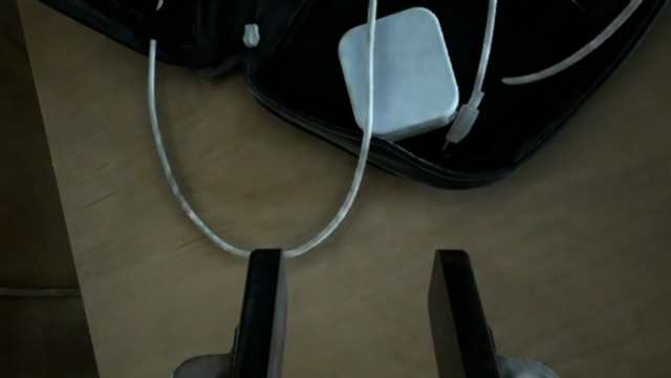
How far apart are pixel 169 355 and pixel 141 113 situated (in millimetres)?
129

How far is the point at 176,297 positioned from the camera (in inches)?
10.50

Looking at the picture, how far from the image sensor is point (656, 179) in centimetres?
21.2

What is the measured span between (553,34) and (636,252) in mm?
94

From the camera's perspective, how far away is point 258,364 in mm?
98

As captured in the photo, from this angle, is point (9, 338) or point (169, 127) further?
point (9, 338)

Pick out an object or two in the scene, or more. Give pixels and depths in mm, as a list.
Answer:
- white charging cable [370, 86]: 206 mm

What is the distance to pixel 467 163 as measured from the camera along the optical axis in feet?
0.735

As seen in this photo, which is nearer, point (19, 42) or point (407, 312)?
point (407, 312)

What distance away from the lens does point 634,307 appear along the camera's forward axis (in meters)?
0.207

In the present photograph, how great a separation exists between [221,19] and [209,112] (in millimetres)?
48

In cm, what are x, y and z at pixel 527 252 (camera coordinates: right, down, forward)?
(8.0, 2.6, 22.1)

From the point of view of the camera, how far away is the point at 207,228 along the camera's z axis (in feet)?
0.874

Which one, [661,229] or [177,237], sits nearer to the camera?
[661,229]

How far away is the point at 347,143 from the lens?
0.228m

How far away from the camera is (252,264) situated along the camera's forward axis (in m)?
0.117

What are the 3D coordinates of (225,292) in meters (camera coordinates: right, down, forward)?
(-0.053, 0.050, 0.259)

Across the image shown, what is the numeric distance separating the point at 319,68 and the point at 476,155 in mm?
86
